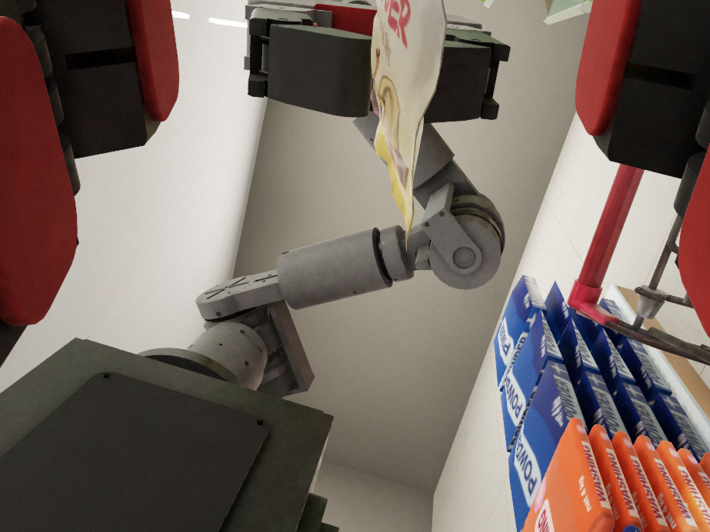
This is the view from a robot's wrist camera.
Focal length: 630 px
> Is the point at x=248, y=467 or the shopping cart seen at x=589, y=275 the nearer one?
the point at x=248, y=467
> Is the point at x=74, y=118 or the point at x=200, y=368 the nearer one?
the point at x=74, y=118
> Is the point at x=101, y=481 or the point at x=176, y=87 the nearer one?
the point at x=176, y=87
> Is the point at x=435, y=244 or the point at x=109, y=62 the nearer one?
the point at x=109, y=62
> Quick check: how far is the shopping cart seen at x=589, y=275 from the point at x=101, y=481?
21.6 inches
